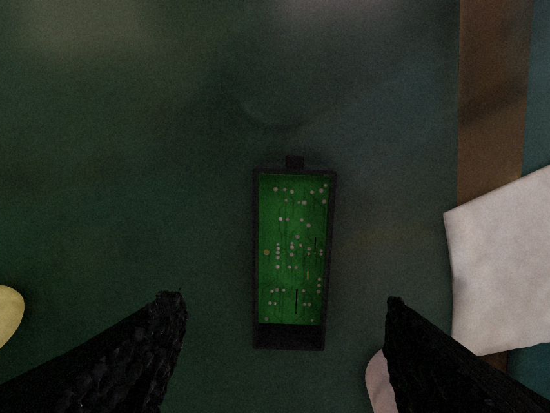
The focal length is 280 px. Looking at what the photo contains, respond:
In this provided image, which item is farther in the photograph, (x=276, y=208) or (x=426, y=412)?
(x=276, y=208)

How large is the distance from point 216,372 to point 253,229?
0.14 meters

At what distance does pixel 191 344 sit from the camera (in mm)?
214

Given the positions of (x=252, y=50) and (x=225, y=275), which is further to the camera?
(x=225, y=275)

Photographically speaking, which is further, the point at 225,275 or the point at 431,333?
the point at 225,275

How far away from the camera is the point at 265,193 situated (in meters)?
0.15

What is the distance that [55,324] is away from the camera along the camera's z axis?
0.22 metres

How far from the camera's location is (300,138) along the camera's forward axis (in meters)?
0.17

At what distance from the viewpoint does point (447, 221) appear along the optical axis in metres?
0.18

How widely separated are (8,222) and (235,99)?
17.3 cm

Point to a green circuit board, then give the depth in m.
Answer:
(289,205), 0.148 m

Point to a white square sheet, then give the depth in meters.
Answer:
(535, 248), 0.178 meters

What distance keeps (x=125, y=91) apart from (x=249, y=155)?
8.1 cm

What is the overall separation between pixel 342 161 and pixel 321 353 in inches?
5.60

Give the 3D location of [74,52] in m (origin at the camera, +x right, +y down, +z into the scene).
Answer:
(-0.115, -0.088, 0.170)

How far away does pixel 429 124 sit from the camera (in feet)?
0.55

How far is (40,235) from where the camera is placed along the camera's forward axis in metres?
0.20

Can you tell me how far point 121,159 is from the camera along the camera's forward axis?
0.602ft

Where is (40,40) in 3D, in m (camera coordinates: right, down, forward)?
(-0.133, -0.095, 0.169)
